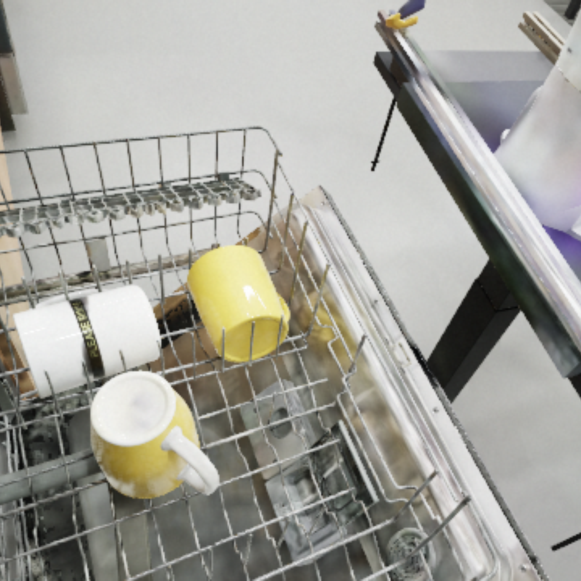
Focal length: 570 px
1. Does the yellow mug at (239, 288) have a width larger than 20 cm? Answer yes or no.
no
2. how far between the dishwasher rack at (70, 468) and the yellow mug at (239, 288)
about 23.7 cm
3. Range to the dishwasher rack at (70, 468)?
about 54.9 cm
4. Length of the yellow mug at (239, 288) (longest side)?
about 12.6 cm
